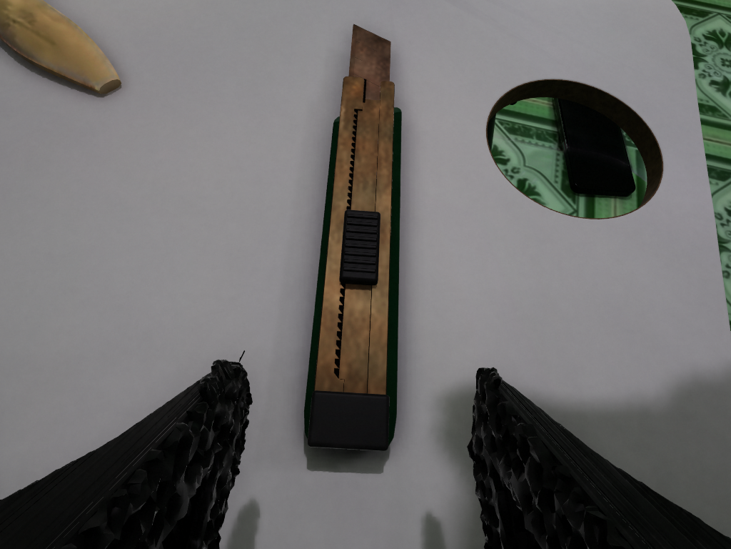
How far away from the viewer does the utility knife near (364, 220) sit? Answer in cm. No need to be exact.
16
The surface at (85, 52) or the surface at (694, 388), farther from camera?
surface at (85, 52)
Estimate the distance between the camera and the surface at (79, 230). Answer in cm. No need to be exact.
17
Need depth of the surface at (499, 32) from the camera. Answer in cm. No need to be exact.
23
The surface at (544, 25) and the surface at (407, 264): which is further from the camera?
surface at (544, 25)
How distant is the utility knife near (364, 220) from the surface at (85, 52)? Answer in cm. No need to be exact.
15
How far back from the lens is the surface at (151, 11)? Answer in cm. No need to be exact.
22
